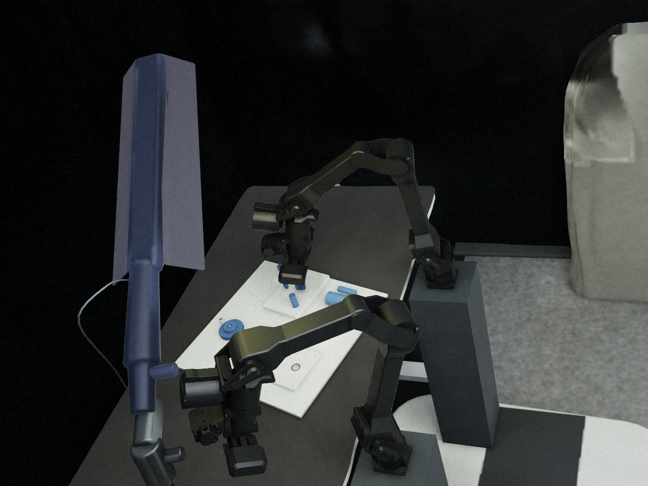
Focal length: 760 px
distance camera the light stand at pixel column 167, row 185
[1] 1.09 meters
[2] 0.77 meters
1
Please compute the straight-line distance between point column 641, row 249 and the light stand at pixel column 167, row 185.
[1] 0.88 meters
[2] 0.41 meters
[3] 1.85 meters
3
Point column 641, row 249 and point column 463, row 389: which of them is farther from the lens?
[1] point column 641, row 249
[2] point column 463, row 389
1
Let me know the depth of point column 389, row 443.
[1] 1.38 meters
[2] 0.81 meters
1
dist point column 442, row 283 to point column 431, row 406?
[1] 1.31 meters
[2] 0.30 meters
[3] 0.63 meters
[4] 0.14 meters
3
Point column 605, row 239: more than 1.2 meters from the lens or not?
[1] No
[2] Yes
2
